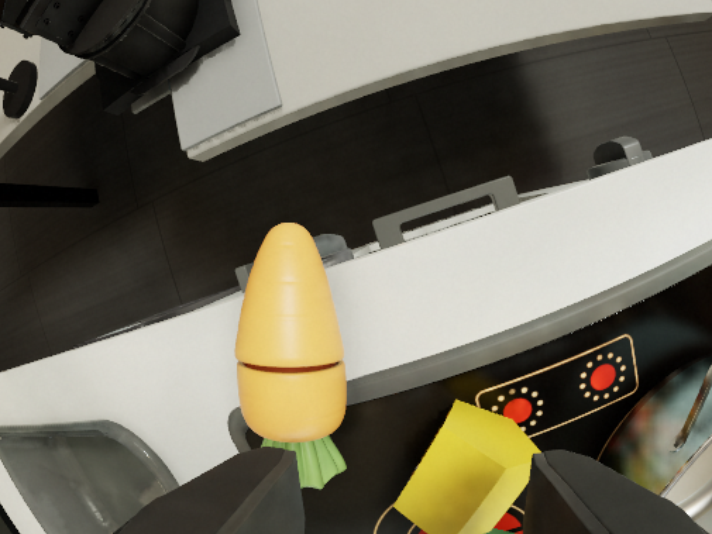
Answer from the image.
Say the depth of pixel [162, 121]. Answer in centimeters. Pixel [162, 121] sits about 74.0 cm away.
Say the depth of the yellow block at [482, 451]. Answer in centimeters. The yellow block at [482, 451] sits about 10.4 cm away.
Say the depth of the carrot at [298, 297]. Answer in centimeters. The carrot at [298, 297] sits about 11.5 cm away.
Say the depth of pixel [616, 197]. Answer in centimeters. Pixel [616, 197] sits about 11.9 cm away.
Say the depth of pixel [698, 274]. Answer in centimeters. Pixel [698, 274] sits about 11.2 cm away.
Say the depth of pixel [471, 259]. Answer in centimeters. Pixel [471, 259] sits about 13.1 cm away.
